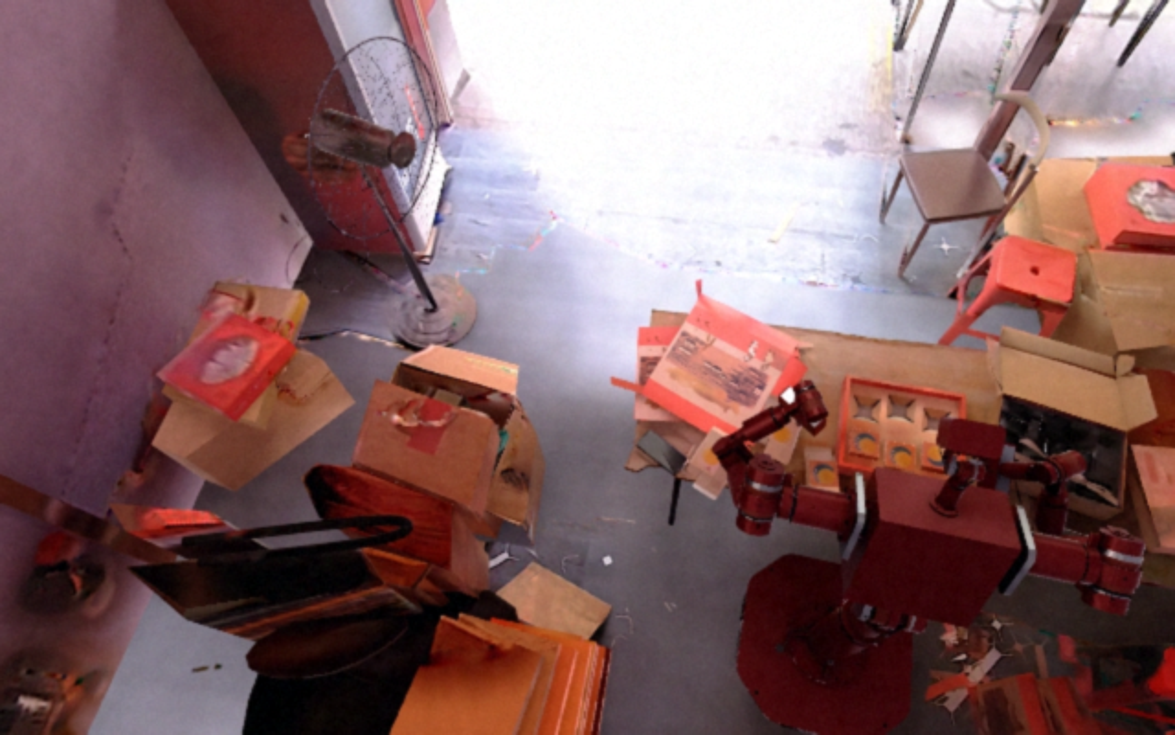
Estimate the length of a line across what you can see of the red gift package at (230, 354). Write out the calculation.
Actual span ≈ 34.4 cm
Edge pixels: (204, 331), (267, 387)
Span in the image = √((267 − 204)² + (387 − 331)²) = 84 px
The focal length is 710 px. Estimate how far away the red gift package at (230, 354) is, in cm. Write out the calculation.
Distance = focal length × actual span / span in the image = 710 × 34.4 / 84 = 290.8 cm
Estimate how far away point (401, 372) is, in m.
2.823
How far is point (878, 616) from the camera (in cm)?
175.9
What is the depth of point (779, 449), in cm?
221.3
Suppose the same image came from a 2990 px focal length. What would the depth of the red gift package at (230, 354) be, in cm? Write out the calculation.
Distance = focal length × actual span / span in the image = 2990 × 34.4 / 84 = 1224.5 cm
